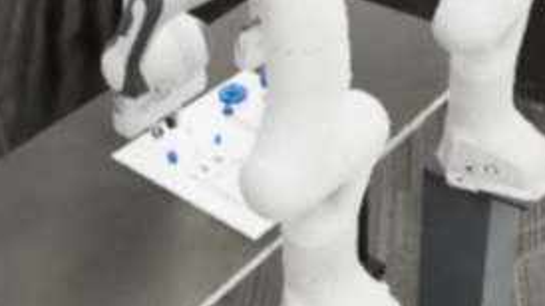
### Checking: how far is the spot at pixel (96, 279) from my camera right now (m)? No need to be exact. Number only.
1.7

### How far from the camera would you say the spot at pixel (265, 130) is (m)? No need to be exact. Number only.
1.4

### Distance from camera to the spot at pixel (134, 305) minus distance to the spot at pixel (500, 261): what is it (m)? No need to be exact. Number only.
-0.4

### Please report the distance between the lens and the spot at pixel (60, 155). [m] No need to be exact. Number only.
2.0

